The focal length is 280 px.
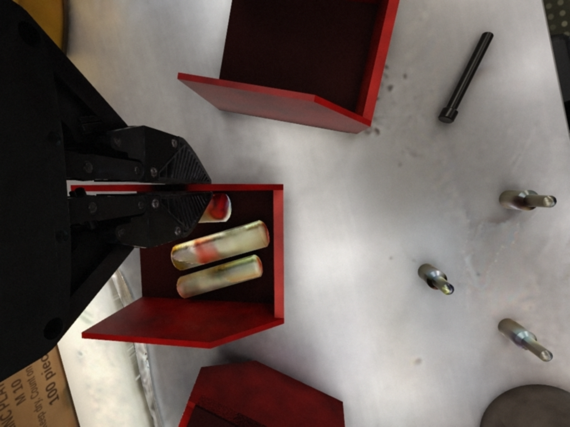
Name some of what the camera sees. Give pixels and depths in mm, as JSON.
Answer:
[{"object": "small tube", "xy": [253, 267], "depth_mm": 211}, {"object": "stepped metal cylinder", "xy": [428, 276], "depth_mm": 220}, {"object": "pale cylinder", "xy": [244, 243], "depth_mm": 207}, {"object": "long dark bolt", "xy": [487, 38], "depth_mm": 212}]

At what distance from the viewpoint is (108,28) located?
261 mm

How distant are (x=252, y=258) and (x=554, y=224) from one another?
24.0 centimetres

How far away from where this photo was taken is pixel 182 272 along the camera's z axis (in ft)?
0.785

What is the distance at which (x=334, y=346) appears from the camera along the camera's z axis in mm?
259

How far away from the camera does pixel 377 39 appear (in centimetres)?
20.5

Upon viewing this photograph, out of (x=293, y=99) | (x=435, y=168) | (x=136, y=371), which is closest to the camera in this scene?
(x=293, y=99)

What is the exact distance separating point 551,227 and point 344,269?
0.167m

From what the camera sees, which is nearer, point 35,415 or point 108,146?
point 108,146

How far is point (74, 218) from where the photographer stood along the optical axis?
90 millimetres

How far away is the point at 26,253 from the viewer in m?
0.063

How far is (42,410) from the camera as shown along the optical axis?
10.15 inches

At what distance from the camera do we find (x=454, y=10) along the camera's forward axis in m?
0.221

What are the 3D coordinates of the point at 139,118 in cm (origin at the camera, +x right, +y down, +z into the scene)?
(-13.6, -8.9, 26.5)

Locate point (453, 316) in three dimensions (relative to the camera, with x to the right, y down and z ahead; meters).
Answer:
(0.144, 0.088, 0.242)

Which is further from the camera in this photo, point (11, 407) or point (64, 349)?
point (64, 349)

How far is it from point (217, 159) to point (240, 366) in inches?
7.42

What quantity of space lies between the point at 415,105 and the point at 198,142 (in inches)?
7.43
